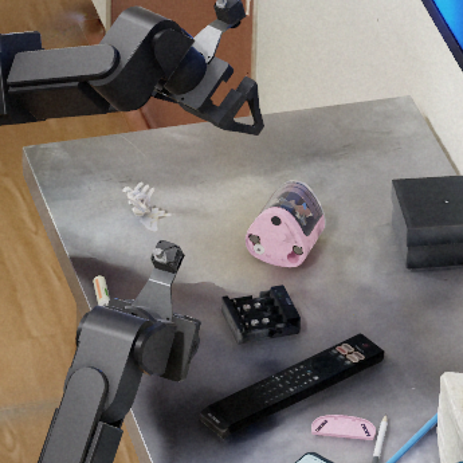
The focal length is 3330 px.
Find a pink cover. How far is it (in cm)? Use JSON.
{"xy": [325, 426], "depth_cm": 373.2}
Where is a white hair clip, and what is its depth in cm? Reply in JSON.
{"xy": [138, 204], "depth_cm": 403.9}
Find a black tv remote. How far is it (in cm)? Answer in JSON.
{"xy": [337, 357], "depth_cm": 381.1}
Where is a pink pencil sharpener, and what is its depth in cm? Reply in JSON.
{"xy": [270, 231], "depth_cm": 394.8}
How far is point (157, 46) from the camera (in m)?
3.742
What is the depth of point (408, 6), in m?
4.305
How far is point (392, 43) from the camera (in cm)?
439.4
